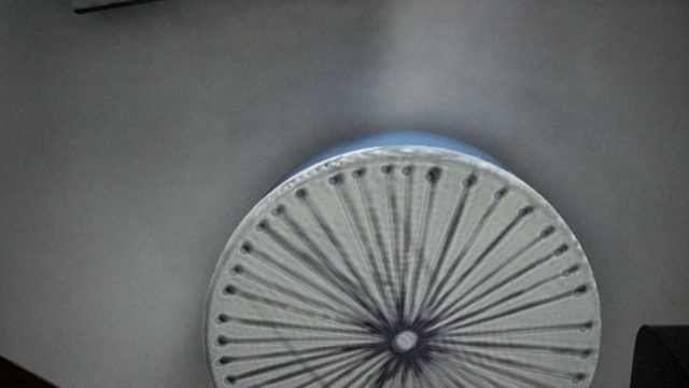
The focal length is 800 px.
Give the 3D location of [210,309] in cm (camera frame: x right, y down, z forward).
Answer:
(-3.4, 2.9, 20.4)

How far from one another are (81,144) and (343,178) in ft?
0.271

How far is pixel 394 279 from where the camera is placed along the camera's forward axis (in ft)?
0.659

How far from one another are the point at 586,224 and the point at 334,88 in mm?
83

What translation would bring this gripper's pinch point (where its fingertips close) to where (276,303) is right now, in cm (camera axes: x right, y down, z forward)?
(-0.7, 0.8, 9.8)

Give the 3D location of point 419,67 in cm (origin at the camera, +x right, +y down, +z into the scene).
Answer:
(2.1, -3.5, 22.0)

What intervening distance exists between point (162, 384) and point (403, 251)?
0.099 meters

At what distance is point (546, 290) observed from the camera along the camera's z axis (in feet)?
0.661

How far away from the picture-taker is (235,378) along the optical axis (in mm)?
210

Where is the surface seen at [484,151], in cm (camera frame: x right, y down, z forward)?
(4.0, -1.2, 22.7)

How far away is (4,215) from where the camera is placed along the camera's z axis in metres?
0.234

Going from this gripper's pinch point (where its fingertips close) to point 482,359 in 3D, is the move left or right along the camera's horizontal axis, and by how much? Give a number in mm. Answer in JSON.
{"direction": "right", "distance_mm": 46}

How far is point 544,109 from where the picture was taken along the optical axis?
223 millimetres

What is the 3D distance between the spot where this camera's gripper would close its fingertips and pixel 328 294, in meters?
0.098

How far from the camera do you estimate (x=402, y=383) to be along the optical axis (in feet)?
0.689

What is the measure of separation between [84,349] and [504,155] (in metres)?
0.140

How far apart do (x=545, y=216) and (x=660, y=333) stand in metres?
0.113

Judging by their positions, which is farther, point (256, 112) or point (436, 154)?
point (256, 112)

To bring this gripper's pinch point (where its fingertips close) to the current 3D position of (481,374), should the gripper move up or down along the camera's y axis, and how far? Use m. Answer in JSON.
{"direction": "down", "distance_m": 0.027}

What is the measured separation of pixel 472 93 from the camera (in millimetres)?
222

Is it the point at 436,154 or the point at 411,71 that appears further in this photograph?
the point at 411,71

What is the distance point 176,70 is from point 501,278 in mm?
104

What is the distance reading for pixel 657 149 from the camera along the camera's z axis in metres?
0.226

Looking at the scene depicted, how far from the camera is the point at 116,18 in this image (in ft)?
0.709
